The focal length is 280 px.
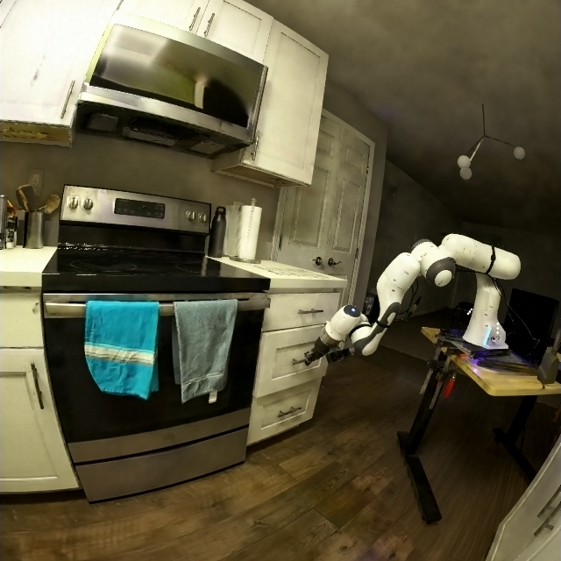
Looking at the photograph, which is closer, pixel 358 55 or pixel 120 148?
pixel 120 148

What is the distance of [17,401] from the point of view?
1.719 feet

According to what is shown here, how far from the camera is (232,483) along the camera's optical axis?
102.8 centimetres

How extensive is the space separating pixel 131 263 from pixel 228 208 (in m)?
0.739

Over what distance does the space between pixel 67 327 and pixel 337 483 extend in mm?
1286

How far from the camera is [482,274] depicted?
955 millimetres

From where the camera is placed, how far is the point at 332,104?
194.4cm

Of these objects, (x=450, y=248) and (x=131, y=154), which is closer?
(x=450, y=248)

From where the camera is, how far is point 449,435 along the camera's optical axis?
1.479 m

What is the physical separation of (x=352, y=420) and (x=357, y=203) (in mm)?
1742

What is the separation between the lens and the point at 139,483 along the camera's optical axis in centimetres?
81.7

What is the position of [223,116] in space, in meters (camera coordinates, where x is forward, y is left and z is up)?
(1.038, 0.236, 0.686)

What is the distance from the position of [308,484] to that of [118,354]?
1026 millimetres

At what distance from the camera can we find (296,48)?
4.076 ft

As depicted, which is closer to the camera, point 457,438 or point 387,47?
point 387,47

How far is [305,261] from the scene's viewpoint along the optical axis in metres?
2.068

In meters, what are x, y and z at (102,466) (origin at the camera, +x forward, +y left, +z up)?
(0.714, 0.625, -0.656)
